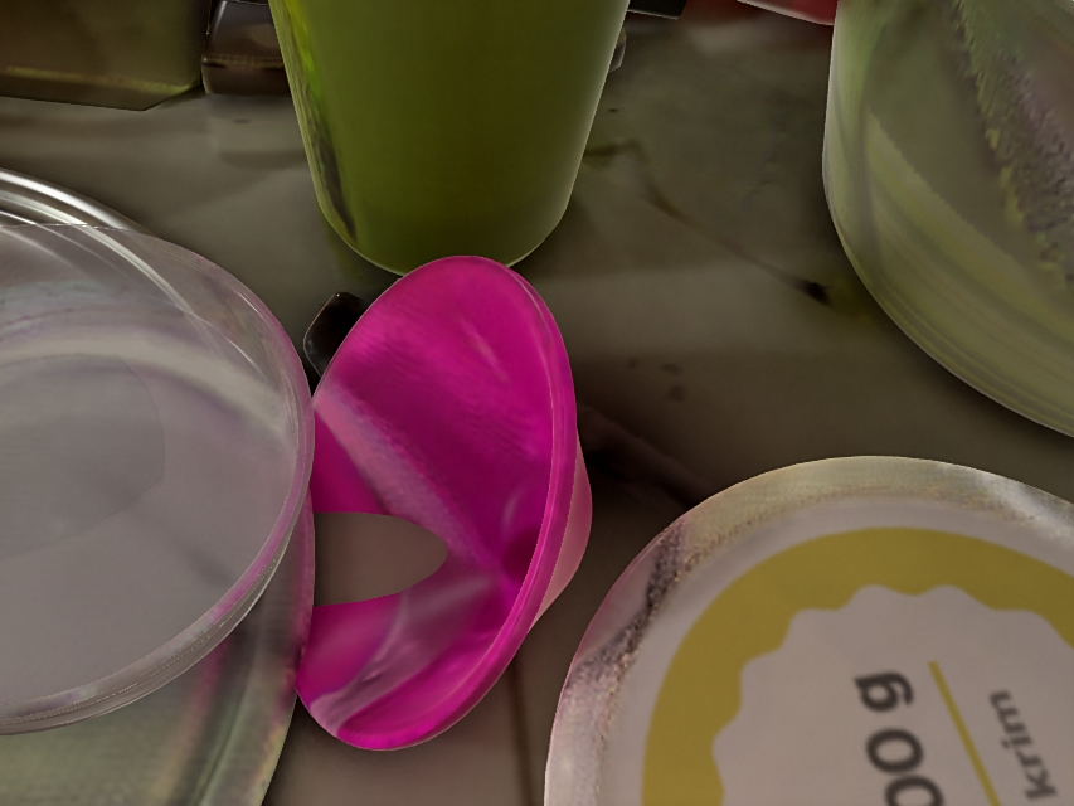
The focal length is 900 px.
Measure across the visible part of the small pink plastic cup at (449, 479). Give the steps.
Real size ≈ 8.3 cm
Edges: (434, 736), (464, 255)
Size in the image = sqrt((464 - 434)^2 + (736 - 255)^2) = 482 px
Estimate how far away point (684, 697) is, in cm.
13.1
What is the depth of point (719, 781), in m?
0.125
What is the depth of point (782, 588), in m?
0.139
